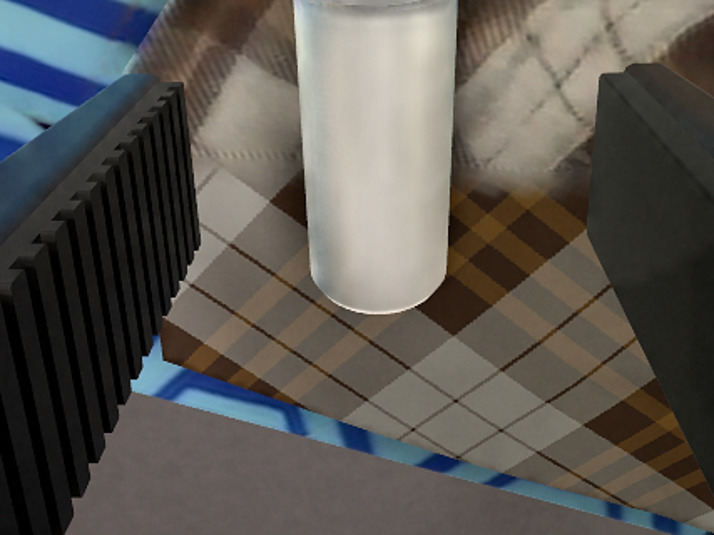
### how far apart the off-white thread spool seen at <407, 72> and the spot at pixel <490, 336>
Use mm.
79 mm.

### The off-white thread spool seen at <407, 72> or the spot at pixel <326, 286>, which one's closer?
The off-white thread spool seen at <407, 72>.

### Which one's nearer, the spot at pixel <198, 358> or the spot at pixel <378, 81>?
The spot at pixel <378, 81>.

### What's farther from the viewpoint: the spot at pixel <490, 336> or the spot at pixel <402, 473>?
The spot at pixel <402, 473>.

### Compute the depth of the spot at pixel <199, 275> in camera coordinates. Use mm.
200 mm.

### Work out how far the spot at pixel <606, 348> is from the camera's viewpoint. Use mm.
201 mm.

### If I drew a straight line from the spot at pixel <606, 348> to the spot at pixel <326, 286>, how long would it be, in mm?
70 mm.

